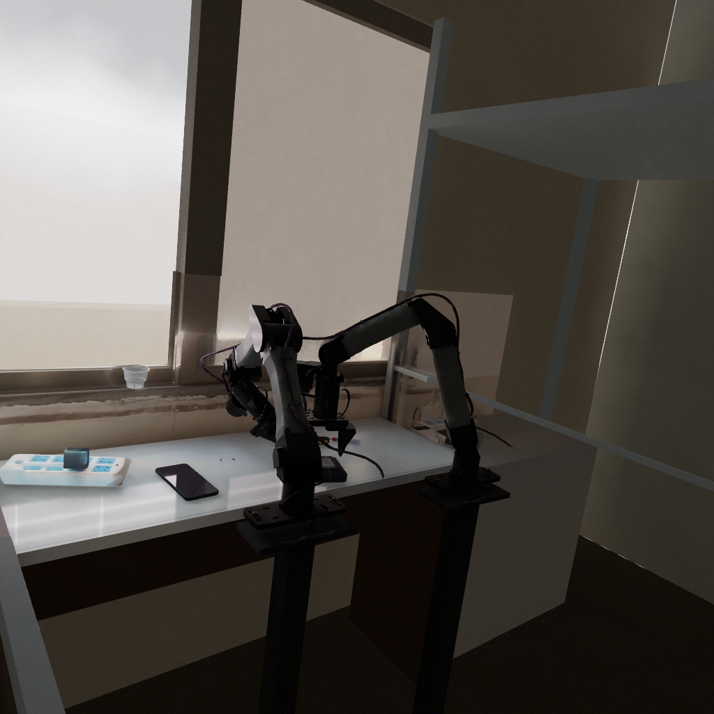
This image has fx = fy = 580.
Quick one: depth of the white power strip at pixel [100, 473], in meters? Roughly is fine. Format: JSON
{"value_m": 1.2}

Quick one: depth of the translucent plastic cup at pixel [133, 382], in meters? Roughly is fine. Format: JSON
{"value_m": 1.4}

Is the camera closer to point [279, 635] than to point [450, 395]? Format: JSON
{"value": true}

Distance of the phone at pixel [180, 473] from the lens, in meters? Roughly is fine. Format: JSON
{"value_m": 1.3}

